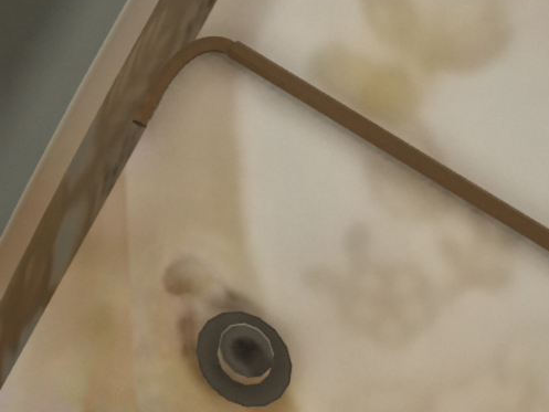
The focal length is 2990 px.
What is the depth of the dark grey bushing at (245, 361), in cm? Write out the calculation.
Actual span ≈ 1.7 cm
Opposite edges: (202, 328), (284, 390)
Span in pixels = √((284 - 202)² + (390 - 328)²) = 103 px
Depth = focal length · actual span / span in pixels = 2990 · 1.7 / 103 = 49.3 cm
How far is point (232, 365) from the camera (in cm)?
48.5
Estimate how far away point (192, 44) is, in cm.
51.5
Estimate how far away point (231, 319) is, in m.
0.50
